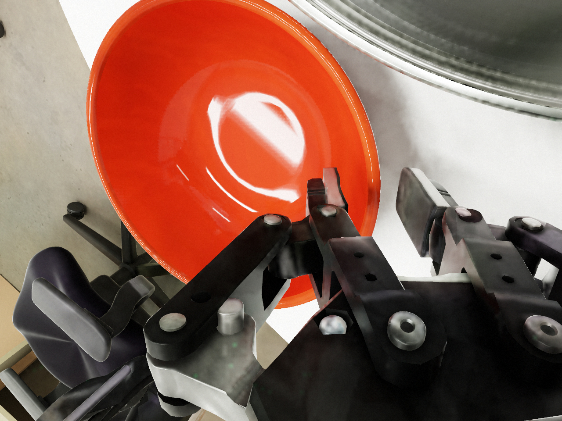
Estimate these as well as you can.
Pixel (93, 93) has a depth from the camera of 19.7 centimetres.
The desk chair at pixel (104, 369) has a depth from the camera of 107.3 centimetres.
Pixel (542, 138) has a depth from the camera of 17.3 centimetres.
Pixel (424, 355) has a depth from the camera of 6.8 centimetres.
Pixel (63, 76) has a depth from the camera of 123.2 centimetres.
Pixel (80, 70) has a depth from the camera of 119.3 centimetres.
